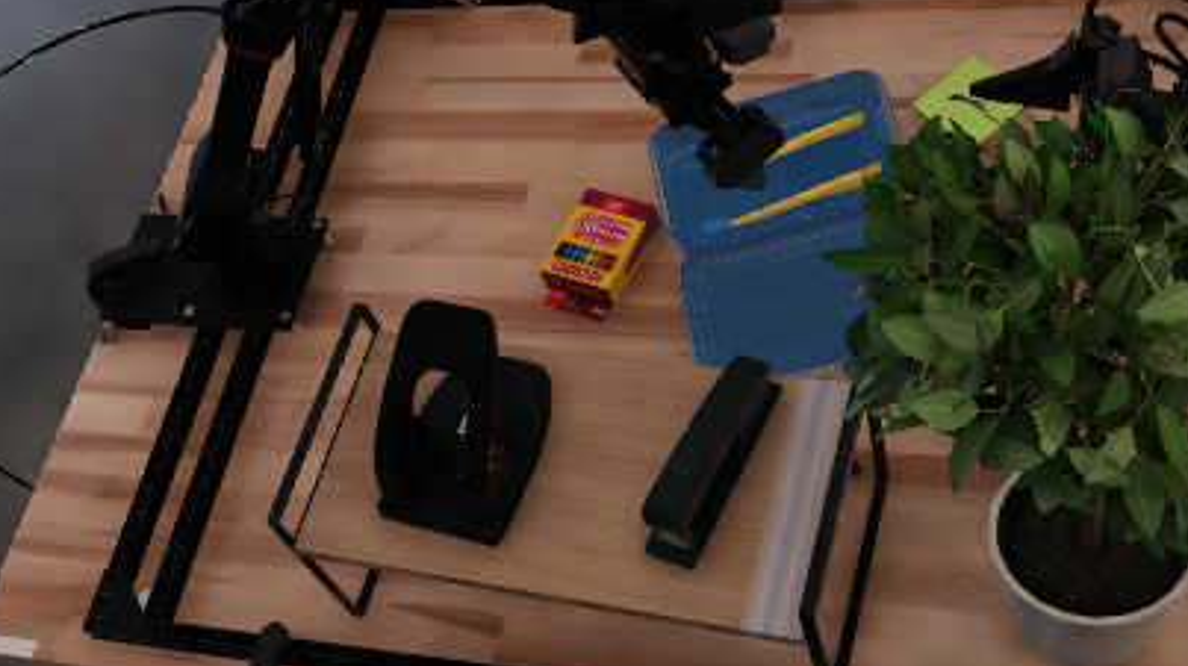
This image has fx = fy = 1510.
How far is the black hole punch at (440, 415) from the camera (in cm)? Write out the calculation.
Real size ≈ 12.7 cm
Endpoints: (380, 400), (545, 443)
Size in pixels = √((545 − 380)² + (443 − 400)²) = 171 px
Distance from the camera = focal length × real size / size in pixels = 1510 × 12.7 / 171 = 112.1 cm
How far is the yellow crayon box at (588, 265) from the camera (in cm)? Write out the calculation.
Real size ≈ 12.0 cm
Endpoints: (563, 311), (627, 197)
Size in pixels = √((627 − 563)² + (311 − 197)²) = 131 px
Distance from the camera = focal length × real size / size in pixels = 1510 × 12.0 / 131 = 138.3 cm
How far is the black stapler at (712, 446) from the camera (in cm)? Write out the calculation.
Real size ≈ 15.8 cm
Endpoints: (656, 559), (756, 360)
Size in pixels = √((756 − 656)² + (559 − 360)²) = 223 px
Distance from the camera = focal length × real size / size in pixels = 1510 × 15.8 / 223 = 107.0 cm
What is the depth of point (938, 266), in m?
0.831
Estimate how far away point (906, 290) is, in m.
0.776
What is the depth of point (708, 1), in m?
1.084
